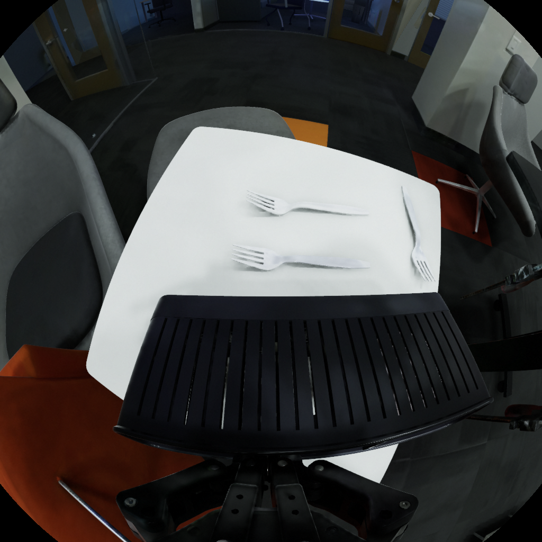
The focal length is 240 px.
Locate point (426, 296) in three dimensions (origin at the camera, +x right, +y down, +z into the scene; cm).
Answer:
(13.4, 2.2, 17.4)

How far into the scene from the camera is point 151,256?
0.263 meters

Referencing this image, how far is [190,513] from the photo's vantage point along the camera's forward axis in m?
0.066

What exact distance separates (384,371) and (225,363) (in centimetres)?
9.9

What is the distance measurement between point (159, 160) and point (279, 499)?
816 millimetres

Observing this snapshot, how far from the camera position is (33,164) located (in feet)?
1.370

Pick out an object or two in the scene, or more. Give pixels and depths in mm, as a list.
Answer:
- fork (270, 263): 261 mm
- grey lounge chair (501, 138): 588 mm
- black rack (342, 385): 122 mm

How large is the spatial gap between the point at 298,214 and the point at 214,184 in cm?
12.1

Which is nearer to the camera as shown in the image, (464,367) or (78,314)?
(464,367)

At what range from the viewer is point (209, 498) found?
8.0 centimetres

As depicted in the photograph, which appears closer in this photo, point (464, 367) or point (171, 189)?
point (464, 367)

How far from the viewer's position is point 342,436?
9.9 cm

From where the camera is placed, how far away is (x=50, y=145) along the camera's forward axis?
0.415 meters

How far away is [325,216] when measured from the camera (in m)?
0.288

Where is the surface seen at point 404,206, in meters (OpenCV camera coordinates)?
(0.195, -0.094, 0.300)

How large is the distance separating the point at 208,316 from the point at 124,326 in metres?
0.149

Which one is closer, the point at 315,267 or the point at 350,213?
the point at 315,267

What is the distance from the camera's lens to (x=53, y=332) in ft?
1.417
